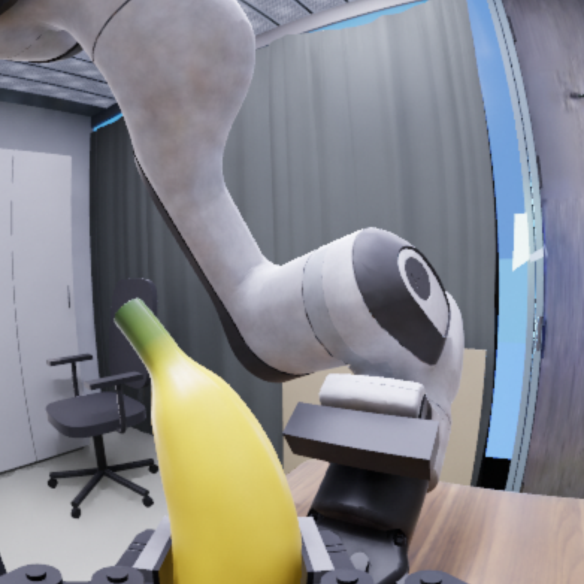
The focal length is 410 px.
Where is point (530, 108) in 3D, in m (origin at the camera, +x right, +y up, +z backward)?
(0.953, 0.708, -1.334)

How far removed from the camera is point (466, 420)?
1497 mm

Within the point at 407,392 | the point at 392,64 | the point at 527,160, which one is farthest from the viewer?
the point at 392,64

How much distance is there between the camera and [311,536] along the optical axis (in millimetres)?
102

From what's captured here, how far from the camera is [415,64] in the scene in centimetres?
150.8

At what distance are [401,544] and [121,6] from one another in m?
0.378

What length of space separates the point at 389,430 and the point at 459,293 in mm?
1423

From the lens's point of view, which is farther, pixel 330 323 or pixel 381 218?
pixel 381 218

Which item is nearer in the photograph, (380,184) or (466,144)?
(466,144)

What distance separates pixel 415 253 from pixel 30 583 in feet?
0.947

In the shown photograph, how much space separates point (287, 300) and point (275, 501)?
0.714ft

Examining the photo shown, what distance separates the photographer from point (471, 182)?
1.453 meters

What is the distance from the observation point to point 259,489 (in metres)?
0.089

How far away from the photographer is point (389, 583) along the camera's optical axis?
204 mm

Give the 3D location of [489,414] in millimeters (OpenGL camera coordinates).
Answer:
(791, -477, -1474)

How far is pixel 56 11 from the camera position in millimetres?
212

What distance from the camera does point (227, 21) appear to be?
22.0cm

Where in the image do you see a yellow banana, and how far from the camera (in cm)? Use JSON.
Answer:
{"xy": [247, 562], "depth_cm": 8.1}
